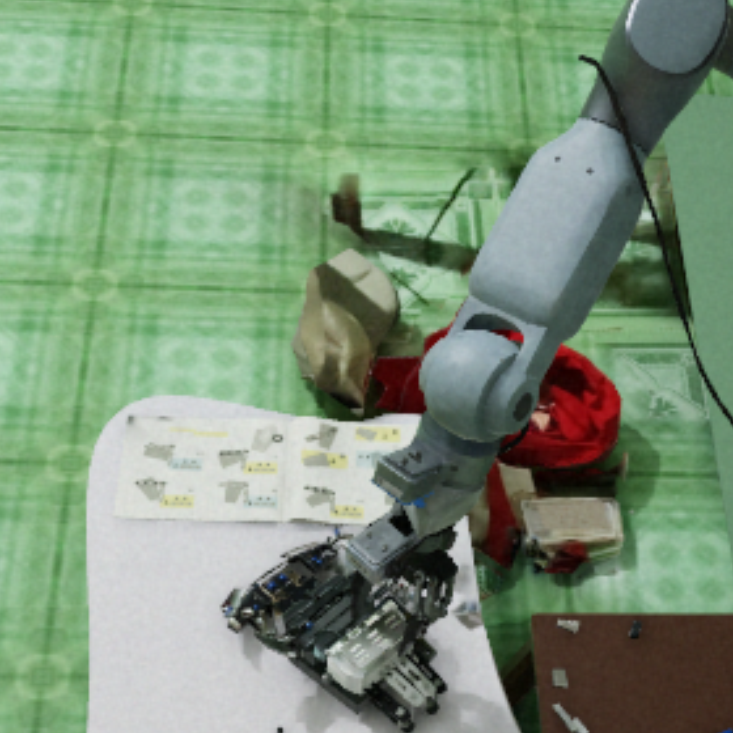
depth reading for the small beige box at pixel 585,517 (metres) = 2.03
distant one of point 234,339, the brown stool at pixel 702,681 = point 234,339
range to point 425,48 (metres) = 2.70
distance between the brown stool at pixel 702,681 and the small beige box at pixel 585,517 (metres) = 0.35
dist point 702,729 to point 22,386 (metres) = 1.02
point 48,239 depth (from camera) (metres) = 2.37
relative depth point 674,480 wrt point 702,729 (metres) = 0.43
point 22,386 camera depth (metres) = 2.19
